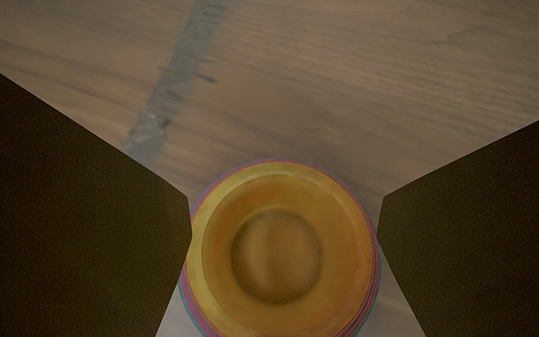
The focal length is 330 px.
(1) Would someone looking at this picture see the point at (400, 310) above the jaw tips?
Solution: No.
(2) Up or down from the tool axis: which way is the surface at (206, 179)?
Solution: Down.
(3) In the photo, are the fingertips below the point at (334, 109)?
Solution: Yes.
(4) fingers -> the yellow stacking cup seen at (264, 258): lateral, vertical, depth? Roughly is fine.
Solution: 0.01 m to the left / 0.05 m down / 0.04 m forward.
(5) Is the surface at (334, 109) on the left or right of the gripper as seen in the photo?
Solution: Right.
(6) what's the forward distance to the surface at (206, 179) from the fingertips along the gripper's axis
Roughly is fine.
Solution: 0.09 m.
